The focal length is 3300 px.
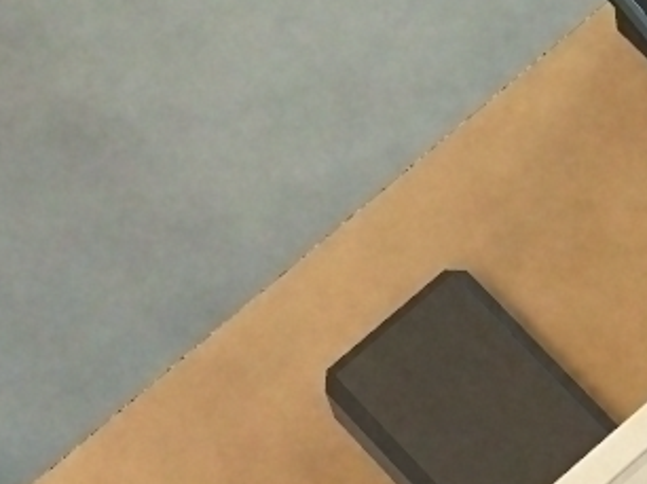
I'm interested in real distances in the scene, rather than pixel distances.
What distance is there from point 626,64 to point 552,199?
0.180 feet

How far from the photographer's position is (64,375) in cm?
127.9

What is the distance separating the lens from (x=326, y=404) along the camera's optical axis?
3.535ft

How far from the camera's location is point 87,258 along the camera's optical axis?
1297 mm

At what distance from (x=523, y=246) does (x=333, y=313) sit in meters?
0.067

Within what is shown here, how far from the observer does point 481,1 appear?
1.319m

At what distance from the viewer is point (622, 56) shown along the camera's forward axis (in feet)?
3.649

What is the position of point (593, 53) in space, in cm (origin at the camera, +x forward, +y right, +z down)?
(111.4, 9.1, -6.4)

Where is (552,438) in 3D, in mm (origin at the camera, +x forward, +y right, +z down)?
(1025, 71, 61)

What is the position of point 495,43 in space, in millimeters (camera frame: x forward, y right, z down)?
(1311, 68, -79)

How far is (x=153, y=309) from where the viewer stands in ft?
4.217

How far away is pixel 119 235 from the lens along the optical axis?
4.262ft

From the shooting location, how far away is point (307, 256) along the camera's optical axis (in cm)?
109.8

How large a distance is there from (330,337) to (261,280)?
7.89 inches

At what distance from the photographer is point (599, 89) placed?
1.108 metres

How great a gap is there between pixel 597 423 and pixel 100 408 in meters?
0.301
